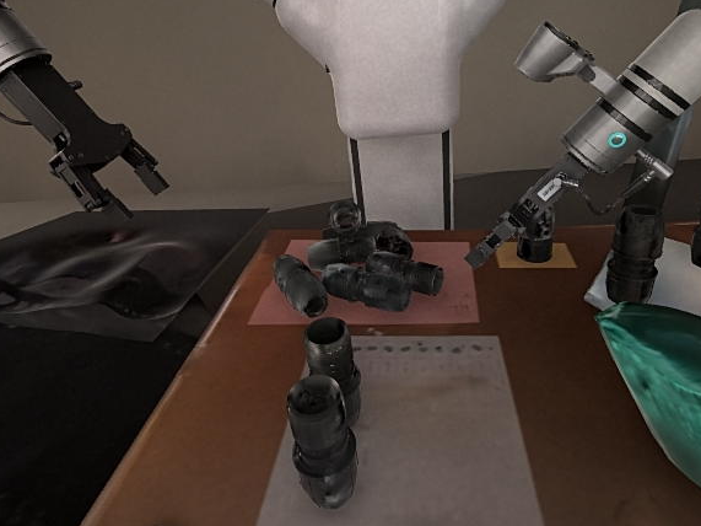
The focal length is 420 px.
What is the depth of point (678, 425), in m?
0.28
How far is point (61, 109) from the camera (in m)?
0.37
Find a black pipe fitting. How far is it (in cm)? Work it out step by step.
Location: (328, 470)
Opposite edges: (315, 375), (331, 509)
Apparent size = sqrt((331 - 315)^2 + (509 - 375)^2) = 135 px
Real size ≈ 9.9 cm
Distance = focal length * real size / apparent size = 420 * 9.9 / 135 = 30.8 cm
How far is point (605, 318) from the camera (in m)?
0.34
